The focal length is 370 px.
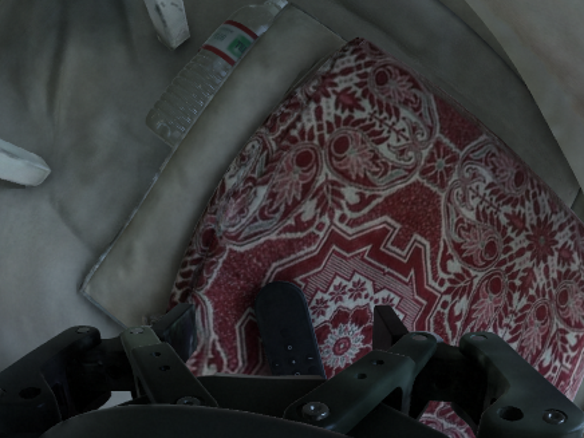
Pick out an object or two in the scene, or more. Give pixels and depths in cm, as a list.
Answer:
- clear plastic water bottle (192,97): 32.8 cm
- black remote (277,335): 24.9 cm

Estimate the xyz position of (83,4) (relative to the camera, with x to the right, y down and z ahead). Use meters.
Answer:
(-0.279, -0.279, 0.378)

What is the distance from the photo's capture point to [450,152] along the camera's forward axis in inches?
11.65

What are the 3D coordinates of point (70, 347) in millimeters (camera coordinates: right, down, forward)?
(-69, 40, 95)

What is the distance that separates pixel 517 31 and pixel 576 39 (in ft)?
0.265

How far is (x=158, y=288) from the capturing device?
302mm

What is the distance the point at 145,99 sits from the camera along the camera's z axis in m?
0.393

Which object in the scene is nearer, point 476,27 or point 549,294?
point 549,294

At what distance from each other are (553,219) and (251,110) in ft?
0.982

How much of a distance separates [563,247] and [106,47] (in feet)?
1.802

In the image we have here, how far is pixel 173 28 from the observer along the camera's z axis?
1.160ft

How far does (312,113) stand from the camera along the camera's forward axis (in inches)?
11.41

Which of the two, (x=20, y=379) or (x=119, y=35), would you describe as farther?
(x=119, y=35)

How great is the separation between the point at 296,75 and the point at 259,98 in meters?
0.044

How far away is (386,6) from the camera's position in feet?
1.435

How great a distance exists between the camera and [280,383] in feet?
0.287

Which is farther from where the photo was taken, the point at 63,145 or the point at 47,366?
the point at 63,145

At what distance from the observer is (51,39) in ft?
1.214
